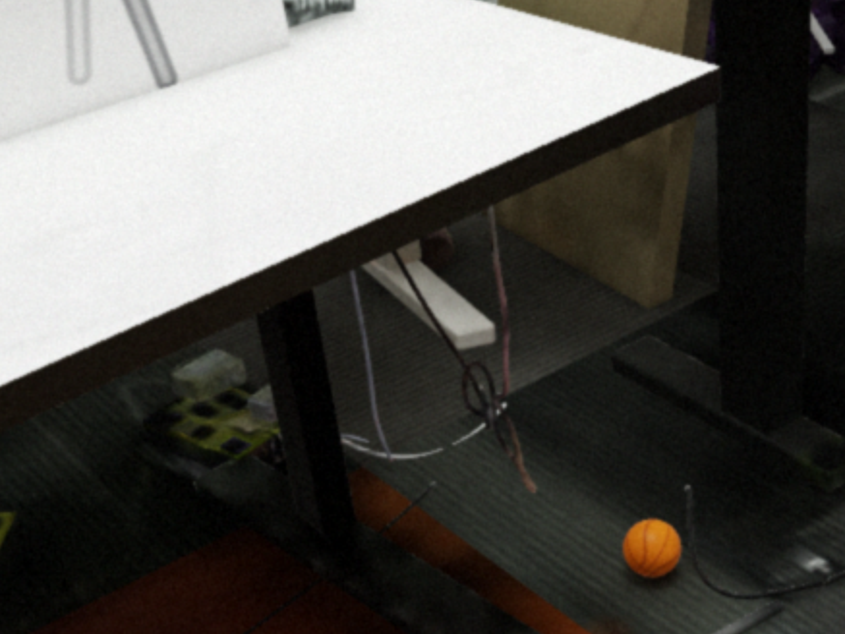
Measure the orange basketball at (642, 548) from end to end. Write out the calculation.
Actual size ≈ 6.1 cm
Endpoints: (622, 548), (680, 548)
Size in the image = 680 - 622 = 58 px
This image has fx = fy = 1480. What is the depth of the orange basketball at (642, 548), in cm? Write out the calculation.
Distance from the camera = focal length * actual size / size in the image = 1480 * 6.1 / 58 = 155.7 cm
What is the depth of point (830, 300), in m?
2.050
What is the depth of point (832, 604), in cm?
153.2
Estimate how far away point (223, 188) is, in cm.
93.7
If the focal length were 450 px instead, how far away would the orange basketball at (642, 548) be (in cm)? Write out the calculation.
Distance from the camera = focal length * actual size / size in the image = 450 * 6.1 / 58 = 47.3 cm
